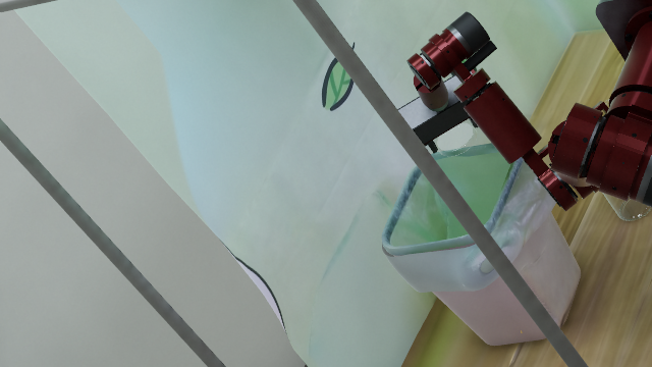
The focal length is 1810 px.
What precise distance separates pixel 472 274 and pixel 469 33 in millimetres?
394

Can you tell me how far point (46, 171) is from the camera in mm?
2658

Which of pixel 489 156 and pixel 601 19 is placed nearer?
pixel 601 19

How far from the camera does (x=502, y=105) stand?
8.843ft

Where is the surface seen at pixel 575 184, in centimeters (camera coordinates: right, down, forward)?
(35.8, 0.1, 259.9)

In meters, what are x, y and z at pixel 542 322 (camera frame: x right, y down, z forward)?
(0.284, 0.182, 2.366)

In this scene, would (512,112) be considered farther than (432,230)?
No

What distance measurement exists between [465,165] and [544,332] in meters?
0.692

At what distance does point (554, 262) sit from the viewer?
2989 mm

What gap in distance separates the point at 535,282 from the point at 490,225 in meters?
0.158

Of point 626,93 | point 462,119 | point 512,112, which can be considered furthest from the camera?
point 462,119

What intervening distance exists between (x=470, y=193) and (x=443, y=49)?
1.470 feet

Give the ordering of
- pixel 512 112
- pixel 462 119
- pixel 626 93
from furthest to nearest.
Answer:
1. pixel 462 119
2. pixel 512 112
3. pixel 626 93

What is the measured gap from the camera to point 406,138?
7.168ft

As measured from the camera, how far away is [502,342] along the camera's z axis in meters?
3.041

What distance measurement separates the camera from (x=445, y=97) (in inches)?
110.10

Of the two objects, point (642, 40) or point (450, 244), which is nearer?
point (642, 40)

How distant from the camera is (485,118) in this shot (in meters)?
2.698

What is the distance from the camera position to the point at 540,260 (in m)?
2.951

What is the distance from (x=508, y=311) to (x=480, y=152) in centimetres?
26.7

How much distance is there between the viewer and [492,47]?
271.7cm

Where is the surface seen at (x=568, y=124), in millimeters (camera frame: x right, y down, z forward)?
(322, -78, 2392)

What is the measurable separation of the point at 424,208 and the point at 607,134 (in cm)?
69.9
